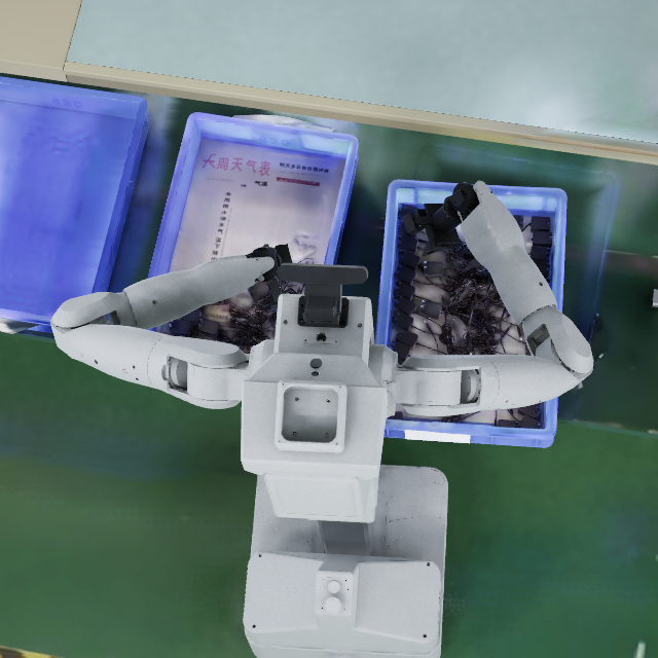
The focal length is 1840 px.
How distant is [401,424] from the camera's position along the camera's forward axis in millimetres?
4222

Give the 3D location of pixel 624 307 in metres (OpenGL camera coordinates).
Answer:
(0.706, 0.050, -4.393)

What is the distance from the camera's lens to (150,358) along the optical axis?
3758mm

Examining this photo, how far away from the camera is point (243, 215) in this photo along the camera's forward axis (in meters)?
4.535

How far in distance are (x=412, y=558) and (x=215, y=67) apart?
1349mm

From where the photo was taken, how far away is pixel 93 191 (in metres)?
4.583

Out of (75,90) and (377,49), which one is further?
(75,90)

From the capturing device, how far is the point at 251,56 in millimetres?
4103

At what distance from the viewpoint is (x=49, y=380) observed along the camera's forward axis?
5.220 meters

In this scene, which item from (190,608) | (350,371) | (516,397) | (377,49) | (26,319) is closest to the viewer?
(350,371)

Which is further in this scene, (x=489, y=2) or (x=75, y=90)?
(x=75, y=90)

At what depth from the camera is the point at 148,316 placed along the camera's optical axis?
3989mm

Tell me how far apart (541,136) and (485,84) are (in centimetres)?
17.5

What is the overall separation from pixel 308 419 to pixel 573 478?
1730 mm

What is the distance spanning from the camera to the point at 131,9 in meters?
4.166

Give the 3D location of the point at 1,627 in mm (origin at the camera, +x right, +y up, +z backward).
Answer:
(-884, -806, -4961)

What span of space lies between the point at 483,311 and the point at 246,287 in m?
0.663
